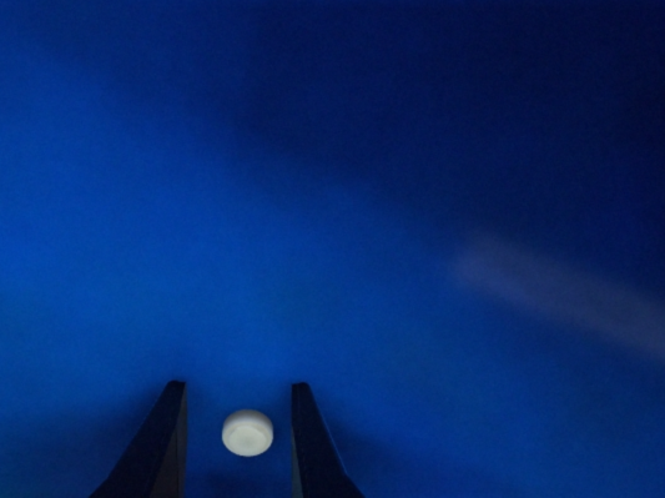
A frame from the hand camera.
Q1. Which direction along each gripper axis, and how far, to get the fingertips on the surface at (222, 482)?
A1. 0.4 cm left, 1.2 cm down, 0.7 cm forward.

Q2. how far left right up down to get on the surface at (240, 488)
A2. 0.1 cm left, 1.4 cm down.

